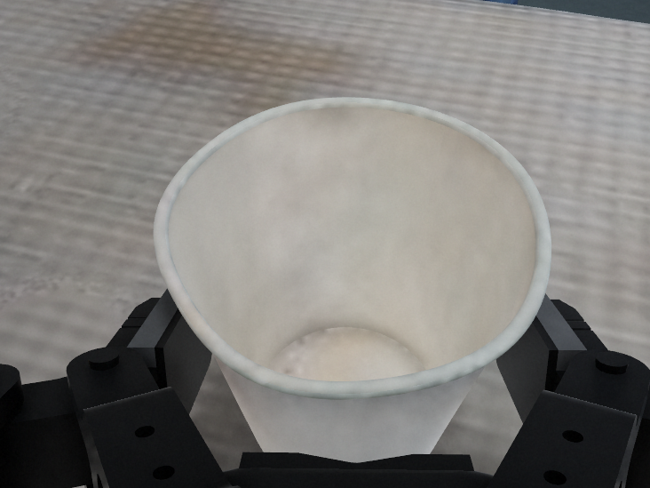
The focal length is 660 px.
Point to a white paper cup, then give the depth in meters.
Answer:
(396, 265), 0.178 meters

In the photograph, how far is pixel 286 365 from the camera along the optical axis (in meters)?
0.192

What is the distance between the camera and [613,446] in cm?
7.9

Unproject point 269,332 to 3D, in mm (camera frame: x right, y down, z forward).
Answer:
(-16, 25, 186)

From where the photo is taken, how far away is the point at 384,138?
0.153 meters

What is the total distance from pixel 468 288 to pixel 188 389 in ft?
0.229

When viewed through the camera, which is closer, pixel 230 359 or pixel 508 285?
pixel 230 359

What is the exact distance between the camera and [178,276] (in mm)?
116

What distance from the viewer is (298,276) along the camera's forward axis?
0.181 m

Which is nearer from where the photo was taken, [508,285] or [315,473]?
[315,473]

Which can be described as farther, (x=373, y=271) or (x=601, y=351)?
(x=373, y=271)

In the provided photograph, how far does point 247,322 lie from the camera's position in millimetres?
174

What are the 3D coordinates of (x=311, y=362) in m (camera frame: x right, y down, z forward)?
(-0.004, 0.035, 0.193)

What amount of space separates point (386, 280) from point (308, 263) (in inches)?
0.89

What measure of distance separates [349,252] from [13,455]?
9.9cm

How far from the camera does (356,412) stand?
0.113 m

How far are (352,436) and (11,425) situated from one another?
0.194 ft

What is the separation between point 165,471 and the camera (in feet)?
0.252
